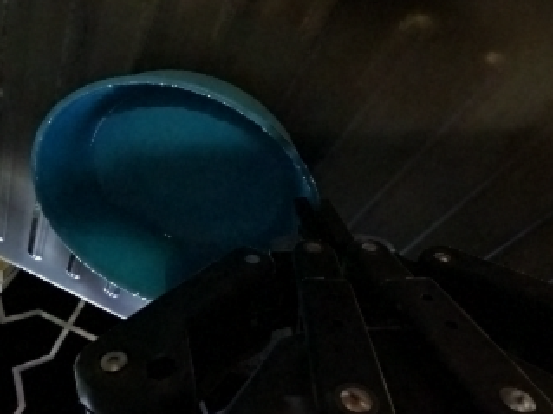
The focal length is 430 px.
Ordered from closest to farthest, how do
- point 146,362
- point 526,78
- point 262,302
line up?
point 146,362
point 262,302
point 526,78

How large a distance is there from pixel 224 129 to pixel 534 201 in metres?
0.126

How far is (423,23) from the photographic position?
146mm

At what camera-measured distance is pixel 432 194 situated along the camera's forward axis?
19.3 cm

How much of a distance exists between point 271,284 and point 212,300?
0.021m

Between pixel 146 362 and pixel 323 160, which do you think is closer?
pixel 146 362

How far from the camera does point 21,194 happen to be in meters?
0.241

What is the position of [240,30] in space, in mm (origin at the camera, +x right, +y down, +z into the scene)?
(-14, -66, 156)

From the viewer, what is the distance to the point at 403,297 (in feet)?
0.335

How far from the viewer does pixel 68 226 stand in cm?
18.7

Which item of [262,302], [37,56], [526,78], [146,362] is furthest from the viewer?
[37,56]

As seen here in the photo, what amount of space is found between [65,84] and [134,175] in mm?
53

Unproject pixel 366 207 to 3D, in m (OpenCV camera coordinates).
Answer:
(0.039, -0.001, 0.202)

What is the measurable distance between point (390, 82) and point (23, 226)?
232mm

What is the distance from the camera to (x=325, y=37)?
15.4 cm

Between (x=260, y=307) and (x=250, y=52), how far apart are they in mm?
95

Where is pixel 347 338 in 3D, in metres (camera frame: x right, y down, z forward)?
(0.013, 0.025, 0.088)

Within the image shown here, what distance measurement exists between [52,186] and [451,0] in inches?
6.46

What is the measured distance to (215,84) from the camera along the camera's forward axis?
146mm

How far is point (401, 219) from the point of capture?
204 mm

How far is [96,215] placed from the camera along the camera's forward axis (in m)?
0.200

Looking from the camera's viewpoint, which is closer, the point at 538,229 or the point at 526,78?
the point at 526,78

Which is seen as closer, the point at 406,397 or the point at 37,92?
the point at 406,397
